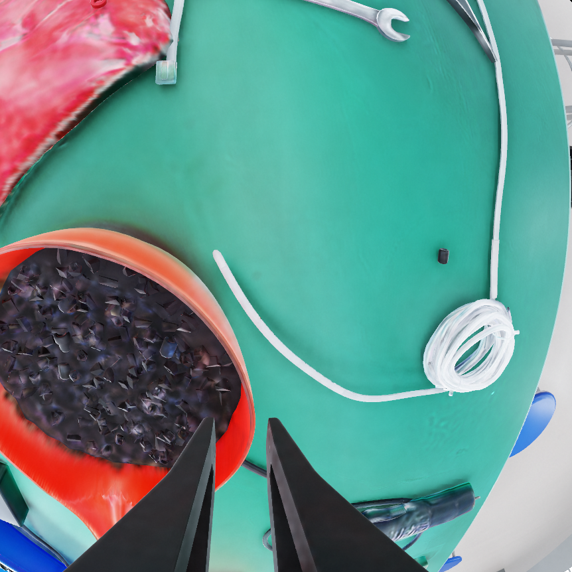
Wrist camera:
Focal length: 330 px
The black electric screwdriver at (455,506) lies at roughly 0.31 meters from the camera.
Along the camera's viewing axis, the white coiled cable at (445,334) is 0.21 meters out.
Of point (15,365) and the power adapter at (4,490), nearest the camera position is point (15,365).
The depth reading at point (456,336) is 0.21 meters.
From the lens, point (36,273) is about 0.12 meters away.
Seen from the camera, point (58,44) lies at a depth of 0.10 meters.
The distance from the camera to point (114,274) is 0.13 meters.
